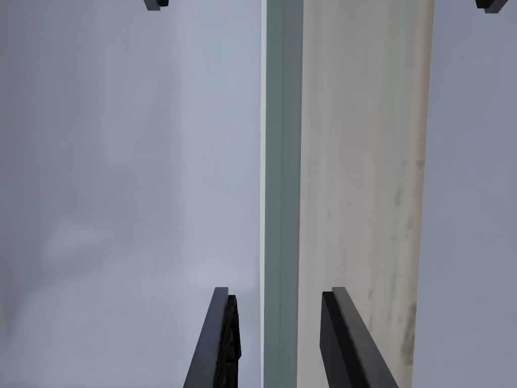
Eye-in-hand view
In the left-right direction, how far is the spot at [295, 0] from the fingers in m? Digits only. Use signs: + is right. 0.003
Align with the spot at [490, 5]: left or right? right
What two moves in the plane at right angles to the fingers would put the TCP in line with the spot at [301, 34] in m? Digits only. Count right and down as positive. (0.005, -0.079)
